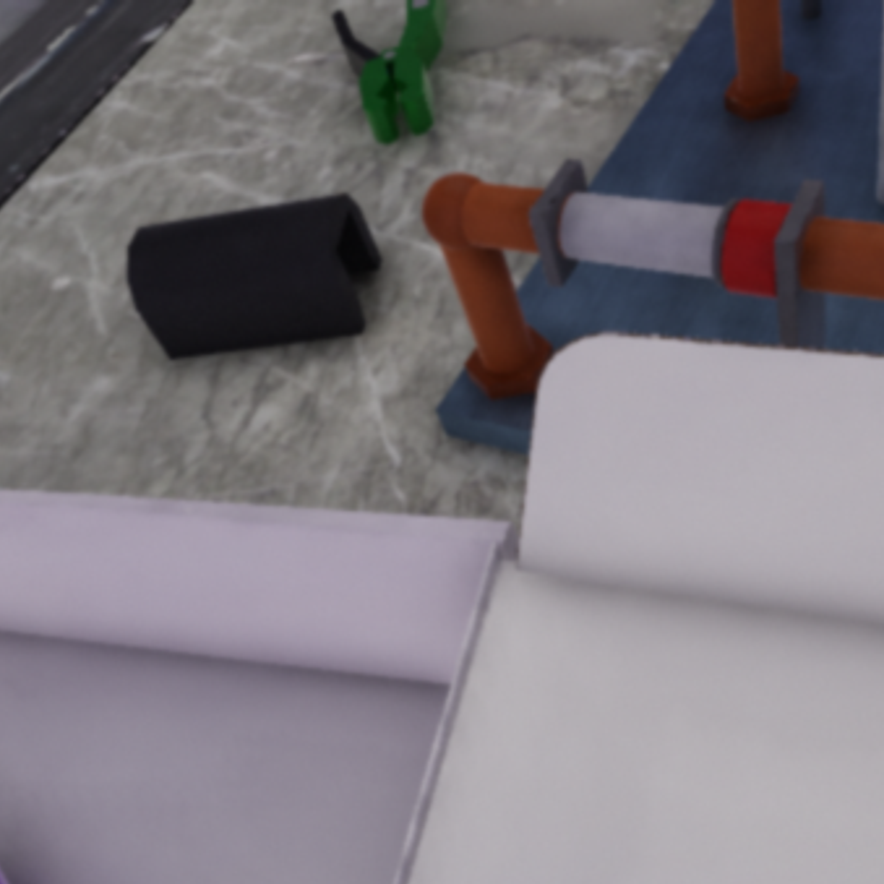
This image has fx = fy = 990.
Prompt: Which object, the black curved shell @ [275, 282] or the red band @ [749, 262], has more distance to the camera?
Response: black curved shell

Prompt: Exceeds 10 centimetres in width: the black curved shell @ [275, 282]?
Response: no

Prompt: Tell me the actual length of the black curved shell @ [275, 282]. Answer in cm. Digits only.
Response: 8.8

